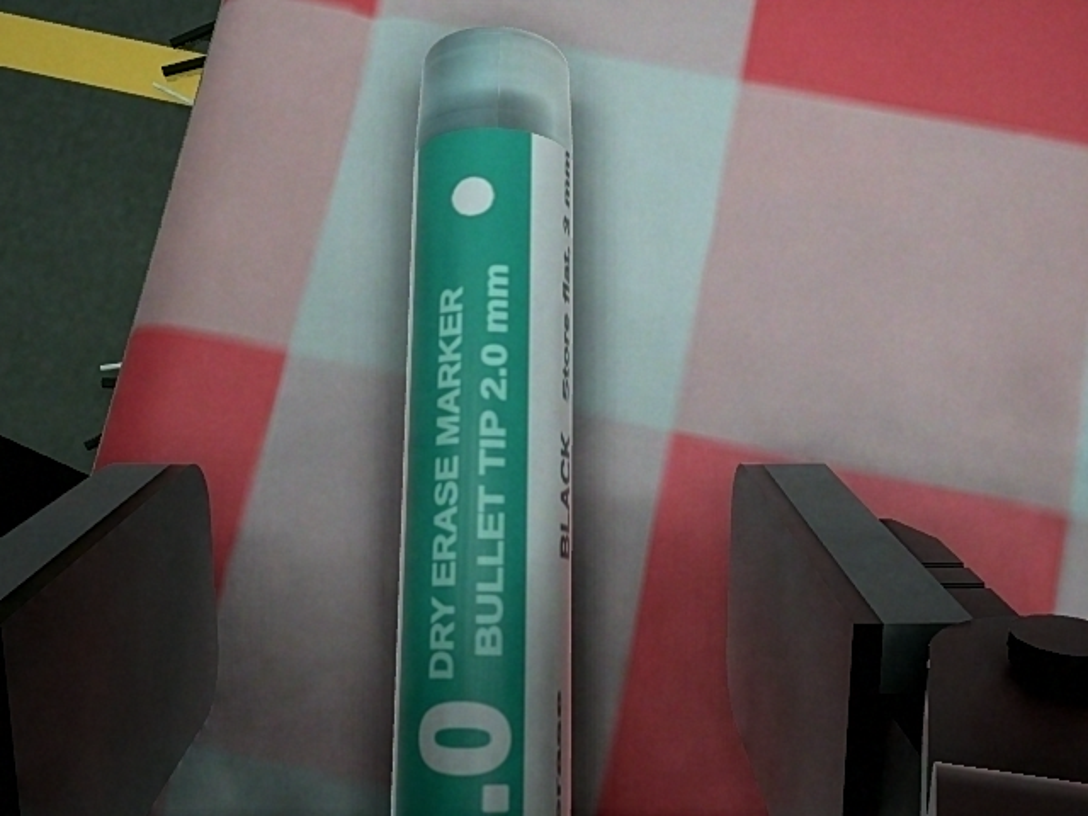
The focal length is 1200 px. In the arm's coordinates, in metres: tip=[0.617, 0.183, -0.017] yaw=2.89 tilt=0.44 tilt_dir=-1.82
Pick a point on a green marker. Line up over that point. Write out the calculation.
Green marker: pixel (519, 145)
Where the gripper would land: (473, 604)
Offset right in the picture ≈ 0.004 m
Offset up in the picture ≈ 0.044 m
Picture right, in the arm's axes = (cos(yaw), sin(yaw)) = (cos(2.89), sin(2.89)) = (-0.969, 0.249)
Picture up, in the arm's axes = (-sin(yaw), cos(yaw)) = (-0.249, -0.969)
Move = offset right · picture right + offset up · picture up = 0.004 · (-0.969, 0.249) + 0.044 · (-0.249, -0.969) = (-0.015, -0.042) m
Target = tip + move = (0.617, 0.183) + (-0.015, -0.042) = (0.602, 0.141) m
Distance to move = √((-0.015)² + (-0.042)²) = 0.045 m
Already lined up (within 0.02 m)? 0.045 ≥ 0.02, so no
